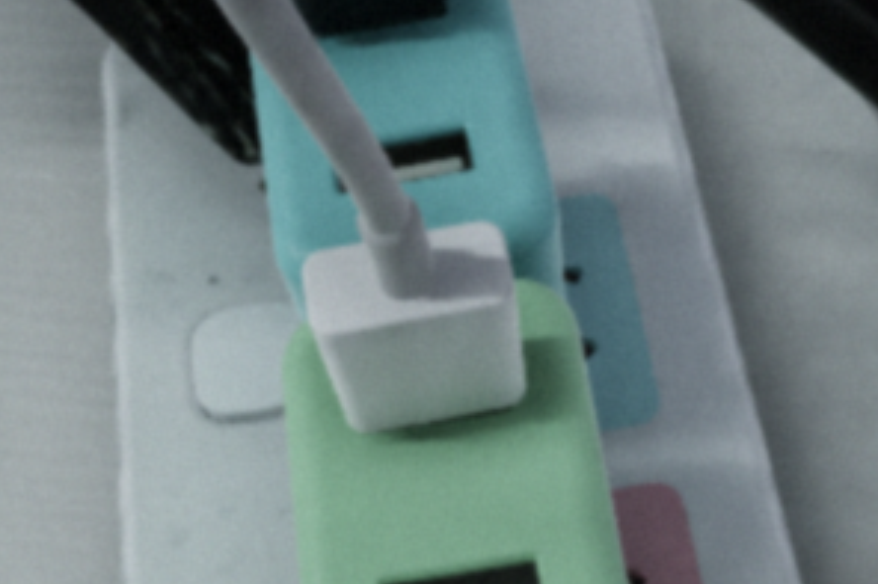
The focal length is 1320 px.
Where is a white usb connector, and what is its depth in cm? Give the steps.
Pixel: (407, 360)
Edge pixels: (318, 345), (517, 311)
Span in pixels = sqrt((517 - 318)^2 + (345 - 311)^2) = 202 px
Physical span ≈ 1.4 cm
Distance from the camera = focal length * physical span / span in pixels = 1320 * 1.4 / 202 = 9.1 cm
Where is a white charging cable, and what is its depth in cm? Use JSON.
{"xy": [259, 7], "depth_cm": 6.3}
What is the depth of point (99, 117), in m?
0.215
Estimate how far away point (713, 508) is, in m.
0.154
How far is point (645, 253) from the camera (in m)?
0.169
